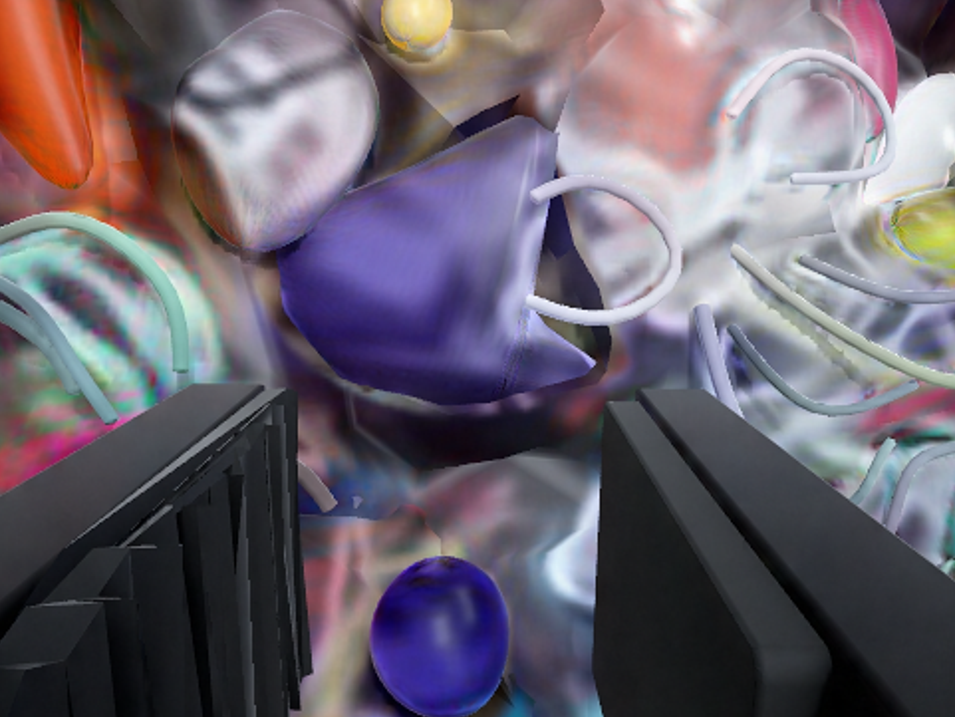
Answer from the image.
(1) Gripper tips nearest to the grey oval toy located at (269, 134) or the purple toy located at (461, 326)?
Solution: purple toy
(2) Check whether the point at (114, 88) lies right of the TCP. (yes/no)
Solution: No.
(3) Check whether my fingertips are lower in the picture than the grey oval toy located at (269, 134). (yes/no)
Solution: Yes.
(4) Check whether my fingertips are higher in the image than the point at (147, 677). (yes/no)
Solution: Yes.
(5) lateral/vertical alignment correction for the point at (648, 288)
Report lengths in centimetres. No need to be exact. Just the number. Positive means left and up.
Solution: [-3, 2]
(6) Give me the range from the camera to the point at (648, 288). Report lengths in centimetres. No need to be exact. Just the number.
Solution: 13
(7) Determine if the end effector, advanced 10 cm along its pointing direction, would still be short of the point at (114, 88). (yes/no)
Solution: No.
